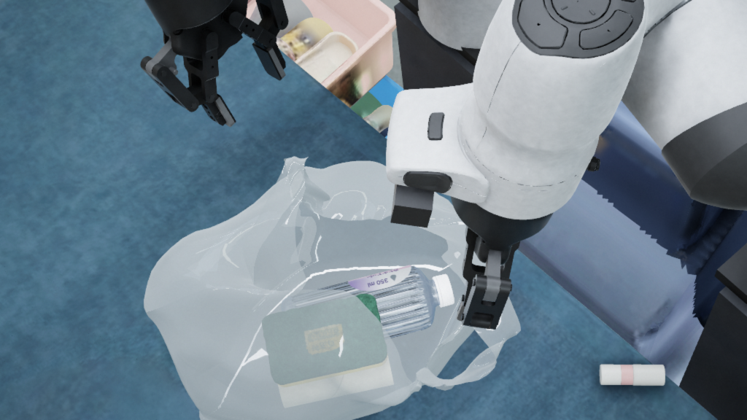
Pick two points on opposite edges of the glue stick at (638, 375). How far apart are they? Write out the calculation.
Actual size ~ 6.1 cm
Edge pixels: (599, 375), (665, 375)
Size in pixels = 665 - 599 = 66 px
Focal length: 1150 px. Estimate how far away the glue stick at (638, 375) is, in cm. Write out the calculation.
Distance from the camera = focal length * actual size / size in pixels = 1150 * 6.1 / 66 = 106.3 cm
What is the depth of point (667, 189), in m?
1.221
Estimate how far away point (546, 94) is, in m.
0.629
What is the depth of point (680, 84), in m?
0.658
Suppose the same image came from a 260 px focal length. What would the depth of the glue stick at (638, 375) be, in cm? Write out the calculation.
Distance from the camera = focal length * actual size / size in pixels = 260 * 6.1 / 66 = 24.0 cm
